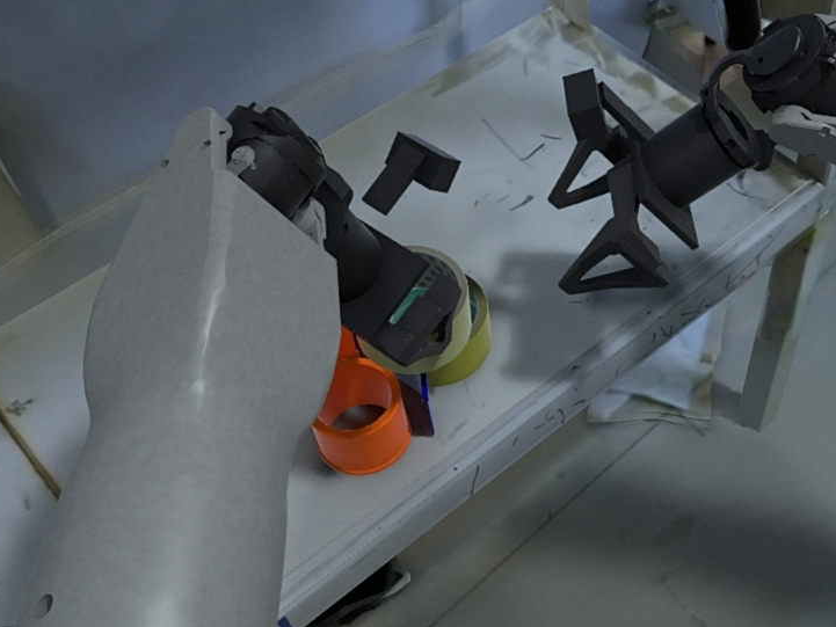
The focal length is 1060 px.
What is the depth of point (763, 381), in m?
1.309
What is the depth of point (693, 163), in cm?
74.1
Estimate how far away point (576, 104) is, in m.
0.708
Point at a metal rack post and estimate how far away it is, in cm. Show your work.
Position in the image: (785, 333)
Edges: (766, 289), (810, 299)
Size in the image = √((810 − 766)² + (299 − 289)²) = 45 px
True size ≈ 5.0 cm
Depth = focal length × true size / size in the image = 1060 × 5.0 / 45 = 117.8 cm
